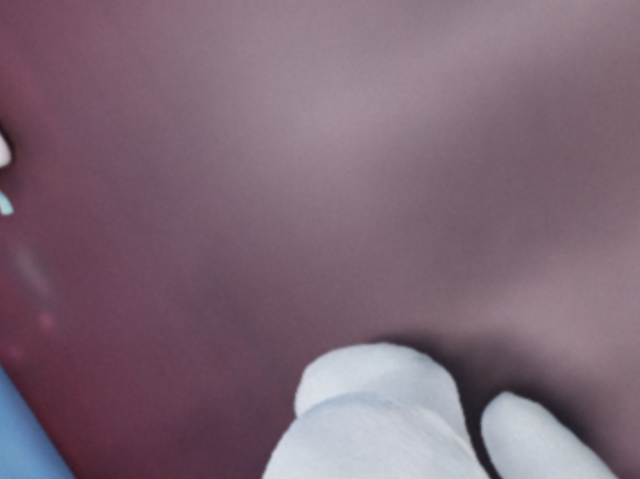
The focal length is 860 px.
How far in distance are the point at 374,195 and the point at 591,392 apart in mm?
122

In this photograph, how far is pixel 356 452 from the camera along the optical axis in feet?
0.56

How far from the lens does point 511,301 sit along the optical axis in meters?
0.35

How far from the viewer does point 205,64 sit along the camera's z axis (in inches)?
14.42

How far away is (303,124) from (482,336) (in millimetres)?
114

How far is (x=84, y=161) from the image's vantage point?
1.254 feet

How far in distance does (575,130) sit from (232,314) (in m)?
0.16

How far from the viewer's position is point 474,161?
35.0 centimetres

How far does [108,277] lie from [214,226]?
5.6cm

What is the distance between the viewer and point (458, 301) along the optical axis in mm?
358

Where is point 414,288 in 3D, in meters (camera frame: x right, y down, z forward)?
(0.040, 0.022, 0.361)

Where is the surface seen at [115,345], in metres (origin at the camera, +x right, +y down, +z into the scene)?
(-0.094, 0.049, 0.391)

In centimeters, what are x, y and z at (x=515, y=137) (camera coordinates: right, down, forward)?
(7.6, -3.8, 34.6)

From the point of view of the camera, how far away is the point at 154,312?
1.264ft

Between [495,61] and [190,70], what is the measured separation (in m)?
0.12

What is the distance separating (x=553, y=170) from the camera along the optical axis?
345 millimetres

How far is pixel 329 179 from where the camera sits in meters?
0.36
